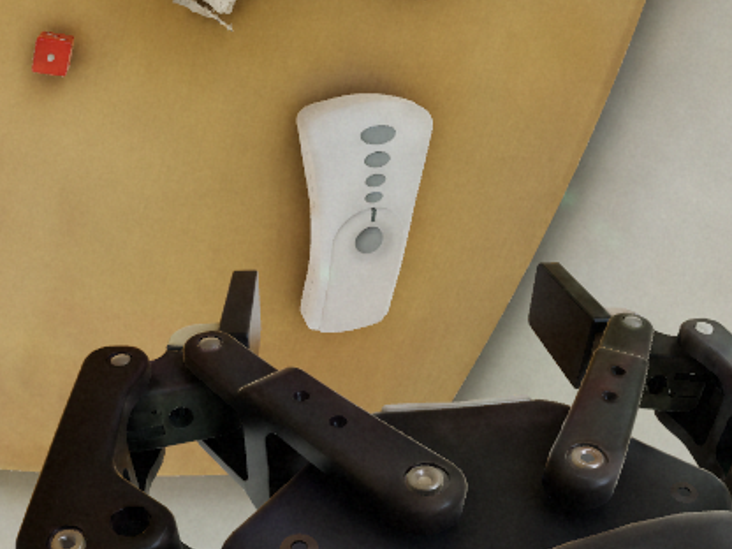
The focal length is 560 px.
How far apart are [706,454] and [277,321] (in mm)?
245

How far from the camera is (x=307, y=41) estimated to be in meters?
0.229

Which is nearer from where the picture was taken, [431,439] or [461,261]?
[431,439]

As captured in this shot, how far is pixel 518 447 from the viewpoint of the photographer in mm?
90

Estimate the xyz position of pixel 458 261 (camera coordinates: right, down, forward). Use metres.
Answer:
(0.058, -0.008, 0.345)

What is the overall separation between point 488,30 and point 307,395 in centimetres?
23.1

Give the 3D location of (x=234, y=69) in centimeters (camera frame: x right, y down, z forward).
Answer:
(-5.6, -8.8, 22.4)

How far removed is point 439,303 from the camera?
36.0cm

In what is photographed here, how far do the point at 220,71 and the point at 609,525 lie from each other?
0.218 m

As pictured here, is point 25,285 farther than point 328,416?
Yes

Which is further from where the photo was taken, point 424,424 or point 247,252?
point 247,252

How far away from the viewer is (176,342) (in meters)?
0.121

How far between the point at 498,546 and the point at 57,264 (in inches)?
9.63

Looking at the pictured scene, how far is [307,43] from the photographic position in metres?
0.229

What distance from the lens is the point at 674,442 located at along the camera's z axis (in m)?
0.297

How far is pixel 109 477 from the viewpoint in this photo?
0.075 m

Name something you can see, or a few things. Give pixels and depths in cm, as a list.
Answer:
- white remote control (366, 233): 25.9 cm
- small red die (48, 51): 17.5 cm

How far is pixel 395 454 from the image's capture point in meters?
0.079
